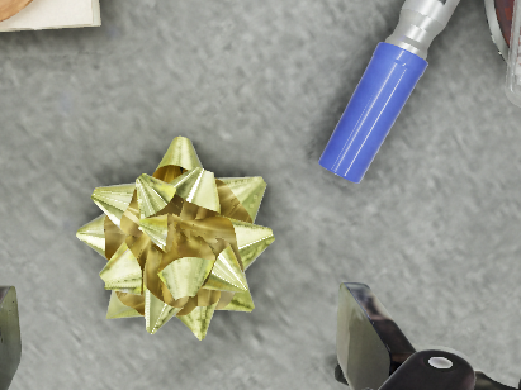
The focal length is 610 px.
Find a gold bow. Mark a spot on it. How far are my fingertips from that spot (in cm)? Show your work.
Where the fingertips would meet: pixel (179, 300), depth ≈ 17.1 cm
Gold bow: pixel (195, 262), depth ≈ 20.1 cm
Ahead = object depth - fingertip depth = 20.1 - 17.1 = 3.0 cm
Right of the fingertips ≈ 0.5 cm
Down from the fingertips ≈ -0.7 cm
Straight-line distance = √(ahead² + right² + down²) = √(3.0² + 0.5² + (-0.7)²) = 3.1 cm
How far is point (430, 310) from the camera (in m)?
0.237
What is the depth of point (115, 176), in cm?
22.5
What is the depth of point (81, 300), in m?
0.237
